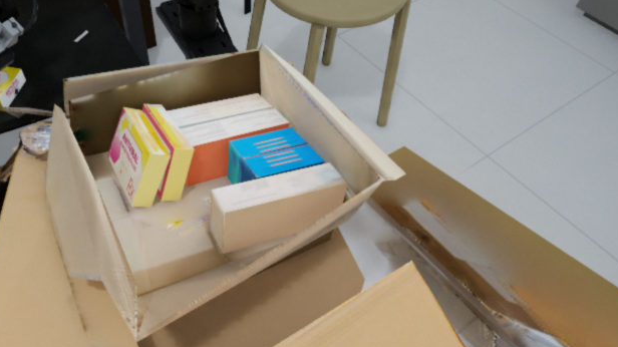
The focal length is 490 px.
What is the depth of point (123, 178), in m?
0.57
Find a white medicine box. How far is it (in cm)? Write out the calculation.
Pixel: (257, 210)
Opposite edges: (210, 223), (346, 189)
Size in pixels = √((346 − 210)² + (223 − 189)²) = 140 px
True size ≈ 15.0 cm
Depth = focal length × true size ÷ size in pixels = 490 × 15.0 ÷ 140 = 52.5 cm
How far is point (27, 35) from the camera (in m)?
0.86
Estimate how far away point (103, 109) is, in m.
0.58
